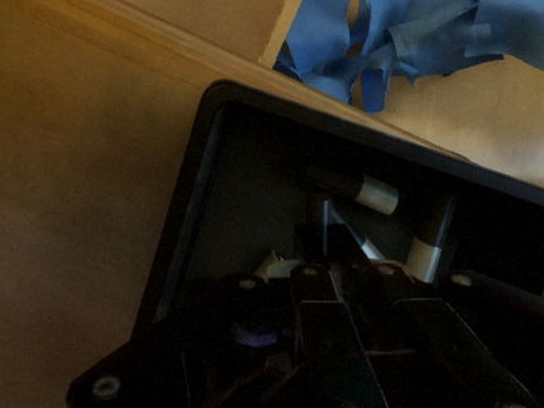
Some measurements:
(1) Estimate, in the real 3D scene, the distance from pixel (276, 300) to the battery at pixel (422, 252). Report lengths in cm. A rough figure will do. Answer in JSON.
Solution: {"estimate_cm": 14}
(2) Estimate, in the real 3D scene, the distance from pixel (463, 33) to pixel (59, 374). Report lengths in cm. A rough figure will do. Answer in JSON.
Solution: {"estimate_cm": 46}
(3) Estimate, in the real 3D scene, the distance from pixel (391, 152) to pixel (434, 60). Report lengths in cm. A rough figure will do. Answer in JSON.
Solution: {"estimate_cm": 36}
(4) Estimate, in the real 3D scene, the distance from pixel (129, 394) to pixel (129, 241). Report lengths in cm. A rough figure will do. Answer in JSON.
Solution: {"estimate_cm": 17}
